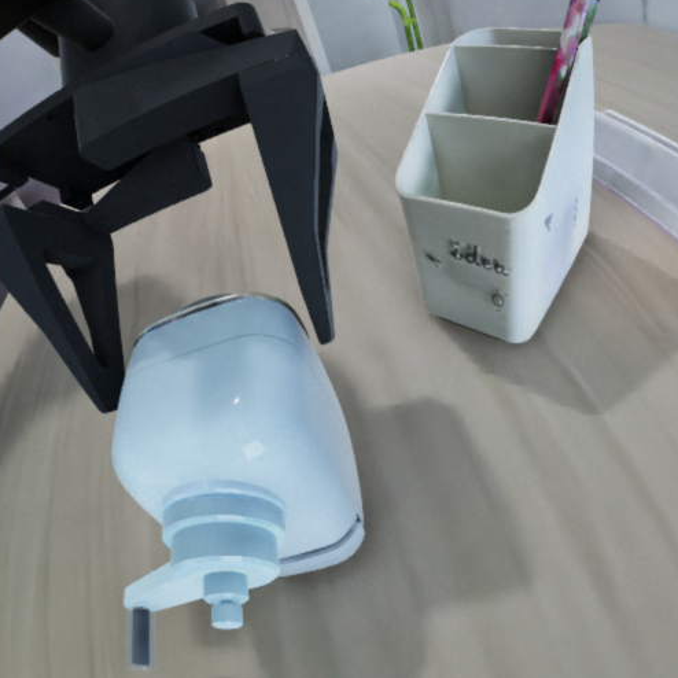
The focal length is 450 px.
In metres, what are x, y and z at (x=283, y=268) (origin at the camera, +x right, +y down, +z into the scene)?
(-0.036, -0.047, 0.292)

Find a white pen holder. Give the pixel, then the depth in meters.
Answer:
(489, 198), 0.196 meters

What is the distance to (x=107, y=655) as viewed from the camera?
0.461 ft

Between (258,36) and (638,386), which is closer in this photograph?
(258,36)

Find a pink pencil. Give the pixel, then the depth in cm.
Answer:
(566, 52), 14.4 cm

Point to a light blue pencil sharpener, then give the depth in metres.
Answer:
[196,430], 0.098 metres

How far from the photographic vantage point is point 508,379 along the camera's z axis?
0.620 ft

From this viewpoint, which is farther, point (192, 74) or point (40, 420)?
point (40, 420)

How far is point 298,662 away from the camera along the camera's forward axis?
12.9 centimetres

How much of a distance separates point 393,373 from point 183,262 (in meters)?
0.212

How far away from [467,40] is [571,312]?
0.148m

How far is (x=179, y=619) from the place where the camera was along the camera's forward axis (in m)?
0.149

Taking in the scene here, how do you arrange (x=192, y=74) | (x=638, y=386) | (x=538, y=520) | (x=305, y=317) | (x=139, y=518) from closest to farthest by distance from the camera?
(x=192, y=74) → (x=538, y=520) → (x=638, y=386) → (x=139, y=518) → (x=305, y=317)

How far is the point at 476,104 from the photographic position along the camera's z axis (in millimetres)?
201

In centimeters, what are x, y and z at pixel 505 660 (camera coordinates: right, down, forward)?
(5.6, 10.3, 11.3)

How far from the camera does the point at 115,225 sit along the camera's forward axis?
16.9 centimetres

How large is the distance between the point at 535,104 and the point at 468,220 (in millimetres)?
79

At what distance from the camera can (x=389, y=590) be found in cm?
14.1

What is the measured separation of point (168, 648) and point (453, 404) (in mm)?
158

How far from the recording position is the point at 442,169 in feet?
0.662
